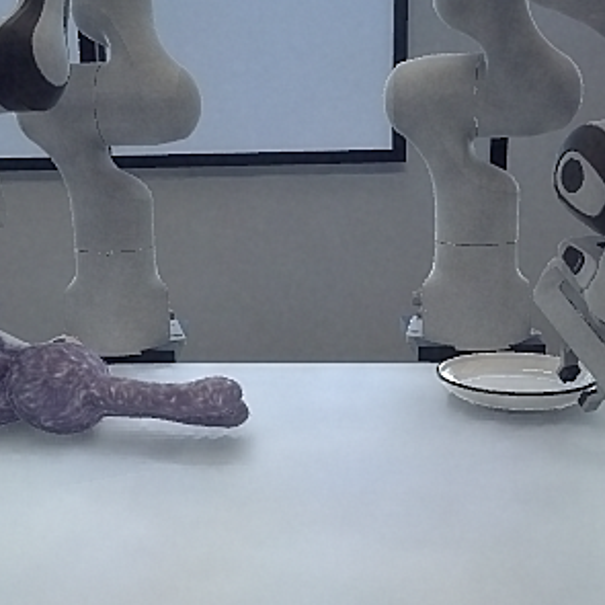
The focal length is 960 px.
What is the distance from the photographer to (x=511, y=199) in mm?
1287

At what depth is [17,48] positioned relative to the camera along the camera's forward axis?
985 mm

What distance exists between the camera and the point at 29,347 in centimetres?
97.4

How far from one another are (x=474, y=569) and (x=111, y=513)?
304 mm

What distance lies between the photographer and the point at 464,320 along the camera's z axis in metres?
1.30

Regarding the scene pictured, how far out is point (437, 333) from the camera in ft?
4.33

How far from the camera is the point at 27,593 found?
65.8 centimetres

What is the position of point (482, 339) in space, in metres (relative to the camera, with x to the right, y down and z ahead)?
(0.240, 0.050, 1.293)

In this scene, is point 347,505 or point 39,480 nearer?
point 347,505

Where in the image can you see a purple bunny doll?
(70,390)

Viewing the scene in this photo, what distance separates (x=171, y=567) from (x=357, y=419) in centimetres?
38.9

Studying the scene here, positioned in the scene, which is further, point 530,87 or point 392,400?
point 530,87

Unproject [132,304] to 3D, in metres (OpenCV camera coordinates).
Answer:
(-0.232, 0.003, 1.291)

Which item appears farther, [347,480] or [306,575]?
[347,480]

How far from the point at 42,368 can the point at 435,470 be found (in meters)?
0.40

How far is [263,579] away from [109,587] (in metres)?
0.11

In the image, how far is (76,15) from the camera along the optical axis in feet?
4.18

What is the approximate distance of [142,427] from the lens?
102.4 cm
